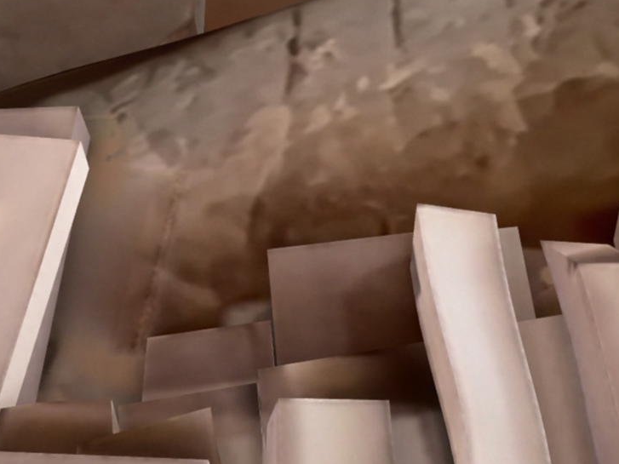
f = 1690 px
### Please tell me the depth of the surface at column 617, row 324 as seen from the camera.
The camera is 545 millimeters from the surface at column 617, row 324.

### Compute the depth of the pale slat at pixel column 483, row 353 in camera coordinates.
Estimated at 545 millimeters.

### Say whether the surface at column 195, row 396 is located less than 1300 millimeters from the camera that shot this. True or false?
true

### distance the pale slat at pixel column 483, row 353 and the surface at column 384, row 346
Best guess: 75 millimeters.

